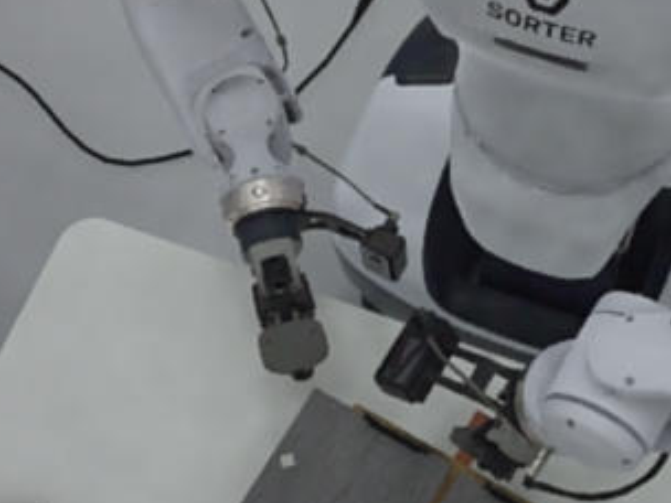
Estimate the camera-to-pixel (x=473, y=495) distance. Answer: Approximately 1.14 m.
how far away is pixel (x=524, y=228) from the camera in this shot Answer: That's 1.23 m.
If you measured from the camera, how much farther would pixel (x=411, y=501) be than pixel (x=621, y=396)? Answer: It's 0.33 m deeper.
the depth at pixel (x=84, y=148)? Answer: 2.19 m or so.
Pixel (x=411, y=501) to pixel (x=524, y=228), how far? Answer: They're about 0.27 m apart.
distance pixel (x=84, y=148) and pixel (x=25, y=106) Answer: About 0.14 m.
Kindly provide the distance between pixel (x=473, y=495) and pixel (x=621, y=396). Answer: Close to 0.35 m.
